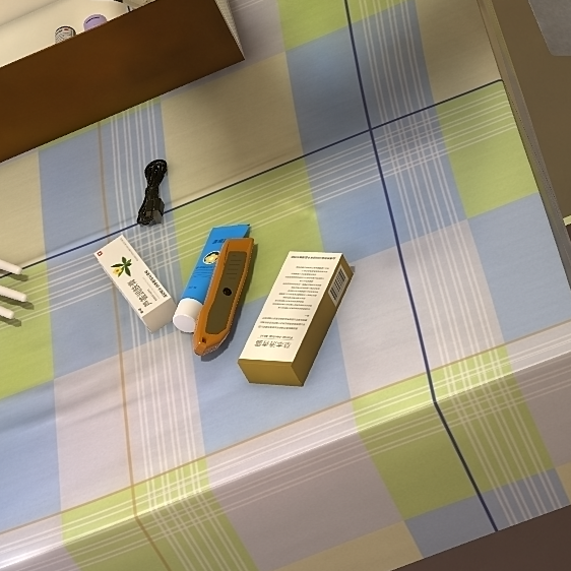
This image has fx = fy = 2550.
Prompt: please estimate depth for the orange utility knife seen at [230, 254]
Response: 2.56 metres

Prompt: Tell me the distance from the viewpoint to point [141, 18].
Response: 2.74 metres

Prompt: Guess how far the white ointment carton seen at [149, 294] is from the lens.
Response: 2.56 metres

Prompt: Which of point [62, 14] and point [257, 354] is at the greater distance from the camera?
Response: point [62, 14]

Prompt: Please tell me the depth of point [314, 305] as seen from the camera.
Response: 2.46 metres

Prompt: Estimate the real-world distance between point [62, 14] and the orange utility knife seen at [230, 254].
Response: 0.56 metres

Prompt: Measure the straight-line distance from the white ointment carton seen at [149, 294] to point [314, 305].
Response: 0.20 metres

